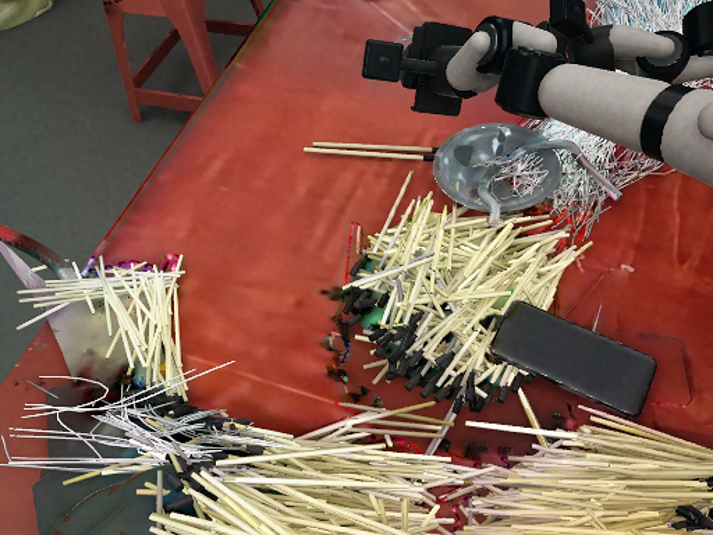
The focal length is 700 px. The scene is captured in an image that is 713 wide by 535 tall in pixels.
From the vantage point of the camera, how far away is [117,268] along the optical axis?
94.9 centimetres

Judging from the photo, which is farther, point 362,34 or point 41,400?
point 362,34

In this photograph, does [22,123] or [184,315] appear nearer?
[184,315]

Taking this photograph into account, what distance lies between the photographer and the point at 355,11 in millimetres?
1292

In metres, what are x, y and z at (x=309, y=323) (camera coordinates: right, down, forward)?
(-0.058, 0.070, 0.866)

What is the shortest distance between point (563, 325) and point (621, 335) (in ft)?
0.234

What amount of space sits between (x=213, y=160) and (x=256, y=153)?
0.220 feet

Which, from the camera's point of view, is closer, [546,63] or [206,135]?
[546,63]

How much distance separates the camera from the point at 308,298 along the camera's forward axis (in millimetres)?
890

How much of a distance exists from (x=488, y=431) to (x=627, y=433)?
0.144 metres

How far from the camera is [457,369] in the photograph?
0.797m

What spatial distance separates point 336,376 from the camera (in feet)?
2.676

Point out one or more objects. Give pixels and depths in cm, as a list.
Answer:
- black phone [547,343]: 79.2 cm
- long thin cream rod [362,153]: 103.7 cm
- grey dish [481,146]: 100.4 cm

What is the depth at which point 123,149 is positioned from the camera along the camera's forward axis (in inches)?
83.94

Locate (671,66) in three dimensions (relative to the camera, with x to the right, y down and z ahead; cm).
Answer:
(35.6, -22.7, 79.2)

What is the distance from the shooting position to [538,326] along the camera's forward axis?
804 millimetres

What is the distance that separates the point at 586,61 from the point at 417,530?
0.570m

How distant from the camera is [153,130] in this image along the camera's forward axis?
2.176 m
